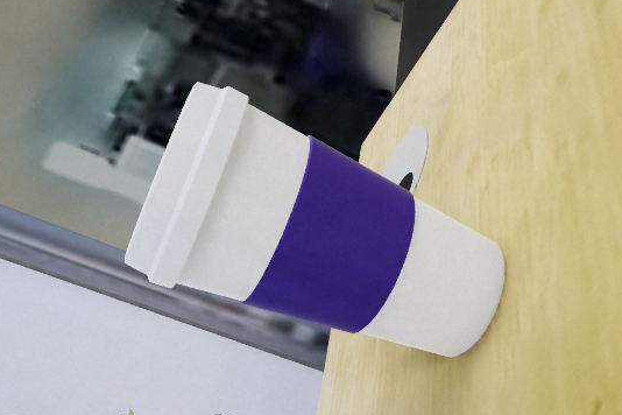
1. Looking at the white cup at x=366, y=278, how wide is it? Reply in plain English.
7.5 cm wide.
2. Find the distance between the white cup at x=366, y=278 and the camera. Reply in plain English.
Looks like 30.4 cm.
